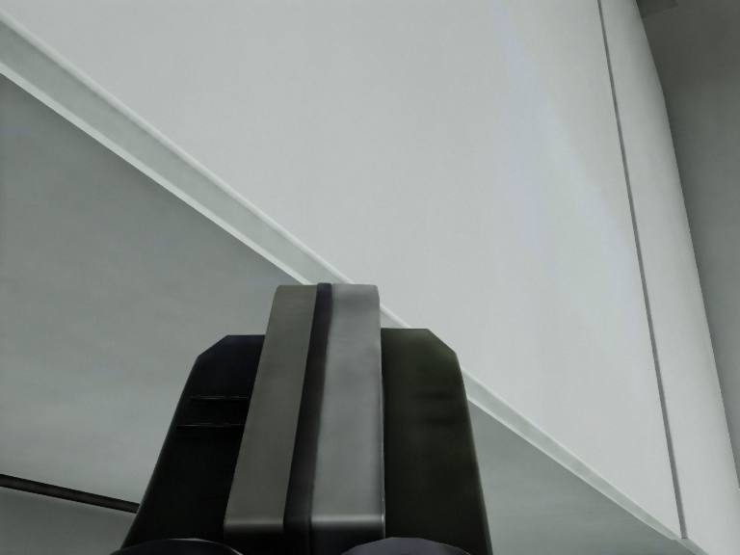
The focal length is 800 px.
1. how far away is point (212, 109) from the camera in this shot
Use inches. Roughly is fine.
4 in.
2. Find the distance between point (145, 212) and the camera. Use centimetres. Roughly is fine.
16 cm.
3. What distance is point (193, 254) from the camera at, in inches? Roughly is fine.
7 in.
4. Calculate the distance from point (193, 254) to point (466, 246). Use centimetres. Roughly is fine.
7 cm.
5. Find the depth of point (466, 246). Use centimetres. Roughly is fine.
20 cm.
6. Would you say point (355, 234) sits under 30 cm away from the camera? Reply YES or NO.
YES.
